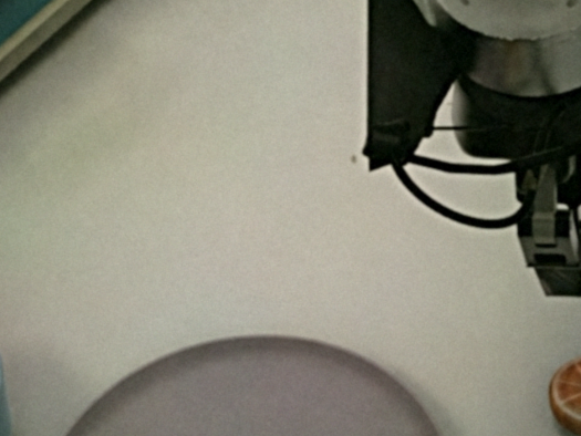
[request] Camera distance of the spot at pixel [39, 194]?
[reply] 156 cm
[request] The spot at pixel [137, 236] is how far from the camera?
[reply] 152 cm
[request] Assess if the spot at pixel [549, 23] is at a larger distance from the camera than the spot at pixel [391, 334].
[reply] no
[request] How far is the spot at pixel [11, 247] from where the picture was taken?
[reply] 153 cm
